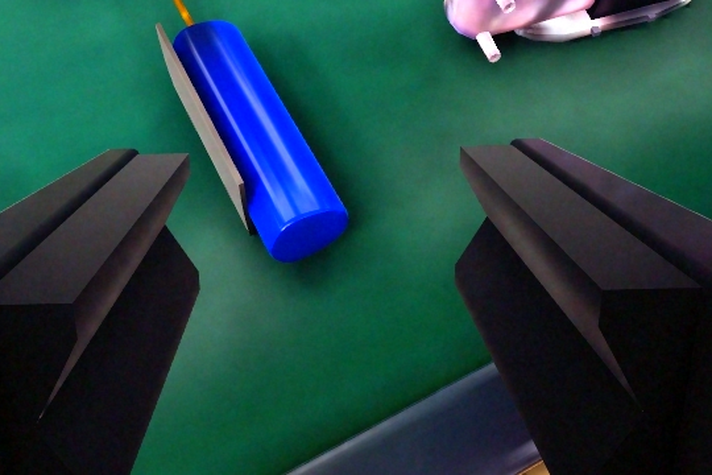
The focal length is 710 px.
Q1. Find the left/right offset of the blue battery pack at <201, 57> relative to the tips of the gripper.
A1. Left 2.9 centimeters

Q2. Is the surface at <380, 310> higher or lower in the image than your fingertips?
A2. Lower

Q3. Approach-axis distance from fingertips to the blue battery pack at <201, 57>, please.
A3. Approx. 7.5 centimeters

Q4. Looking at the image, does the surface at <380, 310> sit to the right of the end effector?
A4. Yes

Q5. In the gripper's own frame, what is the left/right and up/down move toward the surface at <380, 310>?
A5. Right 1.4 centimeters, down 3.6 centimeters

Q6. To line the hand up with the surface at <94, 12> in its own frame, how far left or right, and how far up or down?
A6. Left 6.6 centimeters, up 2.7 centimeters

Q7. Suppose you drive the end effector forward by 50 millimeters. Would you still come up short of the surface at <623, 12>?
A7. Yes

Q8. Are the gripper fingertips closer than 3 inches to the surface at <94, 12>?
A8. No

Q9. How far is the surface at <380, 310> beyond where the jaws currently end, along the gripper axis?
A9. Approx. 4.6 centimeters

